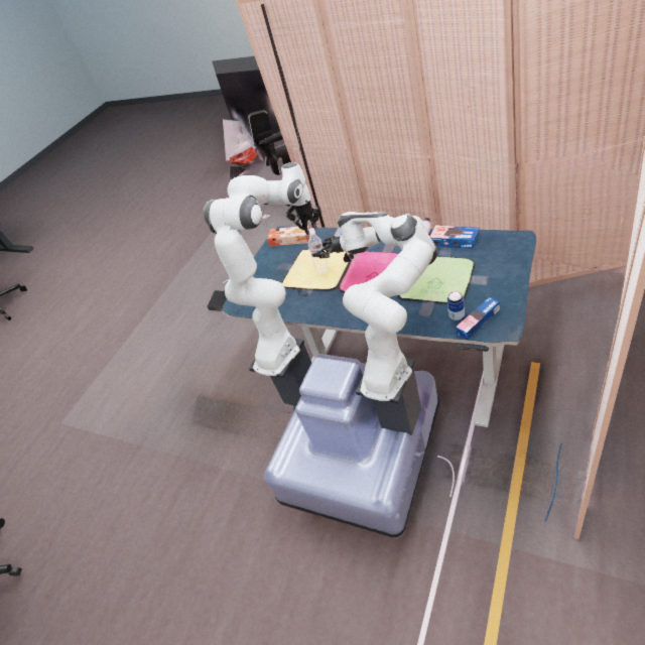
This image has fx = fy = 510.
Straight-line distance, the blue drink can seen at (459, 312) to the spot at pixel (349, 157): 1.5 m.
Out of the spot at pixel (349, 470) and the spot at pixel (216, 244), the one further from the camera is the spot at pixel (349, 470).
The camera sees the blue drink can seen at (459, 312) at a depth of 2.1 m.
